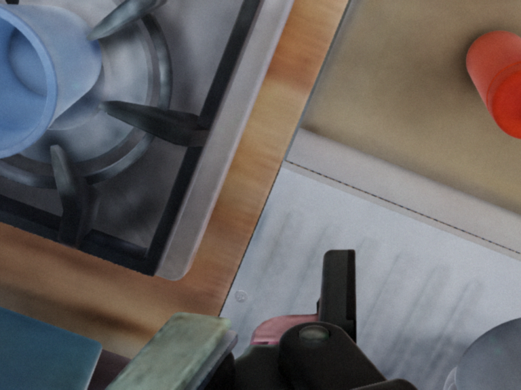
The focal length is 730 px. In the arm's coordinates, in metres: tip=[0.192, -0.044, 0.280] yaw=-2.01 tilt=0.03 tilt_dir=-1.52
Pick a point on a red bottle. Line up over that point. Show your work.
Red bottle: at (509, 59)
Where the gripper would land: (396, 91)
Gap right in the picture: about 0.044 m
Gap up in the picture: about 0.028 m
Picture right, in the arm's axes = (cos(yaw), sin(yaw)) = (cos(-2.01), sin(-2.01)) = (-0.425, -0.905)
Picture up, in the arm's axes = (-sin(yaw), cos(yaw)) = (0.905, -0.425)
Move = gap right * picture right + gap up * picture up = 0.044 * (-0.425, -0.905) + 0.028 * (0.905, -0.425) = (0.007, -0.052) m
Goal = tip + move = (0.192, -0.044) + (0.007, -0.052) = (0.199, -0.096) m
Length of the move = sqrt(0.007^2 + (-0.052)^2) = 0.052 m
Lined up before moving (within 0.02 m)? 0.052 >= 0.02, so no
